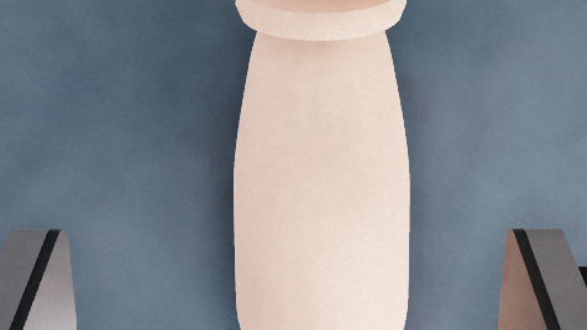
- Are my fingertips within 60 mm of the surface at 253,87? (yes/no)
- yes
- Which direction along each gripper axis, and how far, to get the fingertips on the surface at 287,231?
- left by 0 mm; up by 2 mm; forward by 11 mm
- How far left/right must the TCP travel to sit in line with the surface at 354,225?
- right by 10 mm
- how far forward must the claw go to be level with the surface at 354,225
- 11 mm
- I'm the arm. In my wrist camera, how far is the surface at 354,225 above or below where I'm pointing?
- up by 3 mm
